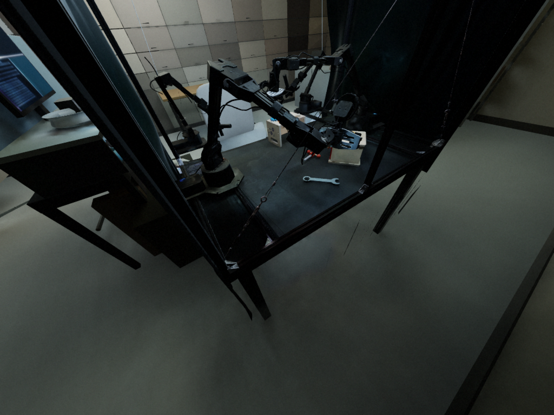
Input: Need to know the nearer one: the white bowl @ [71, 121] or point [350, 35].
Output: The white bowl @ [71, 121]
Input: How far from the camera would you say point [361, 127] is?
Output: Around 1.019 meters
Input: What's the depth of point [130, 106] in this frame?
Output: Around 0.557 meters
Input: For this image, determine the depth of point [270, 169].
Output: Around 0.847 meters
